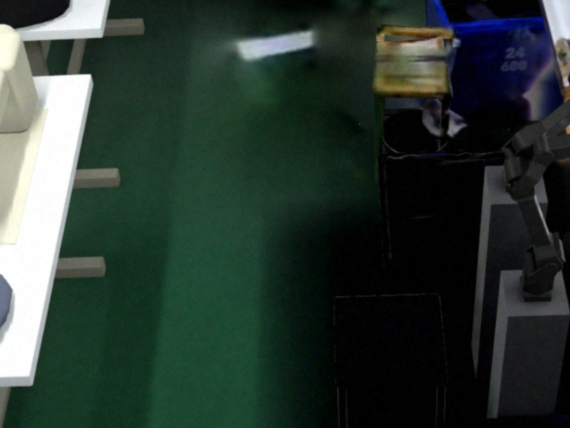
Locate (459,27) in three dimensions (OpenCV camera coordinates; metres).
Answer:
(0.574, -0.613, 3.936)

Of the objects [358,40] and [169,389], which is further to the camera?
[358,40]

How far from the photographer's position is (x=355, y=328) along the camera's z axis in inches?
121.70

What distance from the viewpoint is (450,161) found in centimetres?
358.8

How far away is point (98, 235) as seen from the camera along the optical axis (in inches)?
157.60

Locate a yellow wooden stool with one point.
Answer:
(408,60)

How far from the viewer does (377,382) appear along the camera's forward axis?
2978 millimetres

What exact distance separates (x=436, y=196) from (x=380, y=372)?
68.4 cm

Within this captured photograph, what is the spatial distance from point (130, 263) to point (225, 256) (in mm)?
312

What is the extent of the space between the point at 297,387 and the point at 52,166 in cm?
97.7

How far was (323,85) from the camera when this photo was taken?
4488 mm

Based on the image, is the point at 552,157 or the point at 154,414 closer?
the point at 552,157

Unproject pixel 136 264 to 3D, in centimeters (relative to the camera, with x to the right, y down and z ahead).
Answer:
(-48.6, 16.6, 389.6)

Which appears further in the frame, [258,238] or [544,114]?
[544,114]

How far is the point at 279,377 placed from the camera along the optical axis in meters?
3.539

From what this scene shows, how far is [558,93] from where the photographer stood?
417.8cm

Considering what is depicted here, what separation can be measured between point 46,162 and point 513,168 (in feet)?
4.294

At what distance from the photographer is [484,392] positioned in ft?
11.330
